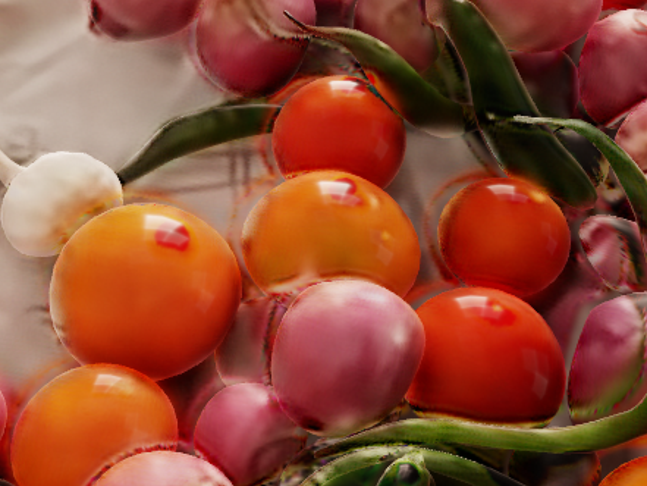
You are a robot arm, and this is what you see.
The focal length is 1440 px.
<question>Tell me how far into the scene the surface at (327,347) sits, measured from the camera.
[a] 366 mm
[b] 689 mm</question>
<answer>a</answer>
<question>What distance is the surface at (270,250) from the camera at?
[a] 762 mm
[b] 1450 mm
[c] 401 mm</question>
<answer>c</answer>
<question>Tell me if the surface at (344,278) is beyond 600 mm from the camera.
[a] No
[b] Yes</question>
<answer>a</answer>
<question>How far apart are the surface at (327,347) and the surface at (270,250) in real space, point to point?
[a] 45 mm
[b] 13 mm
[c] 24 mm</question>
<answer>a</answer>
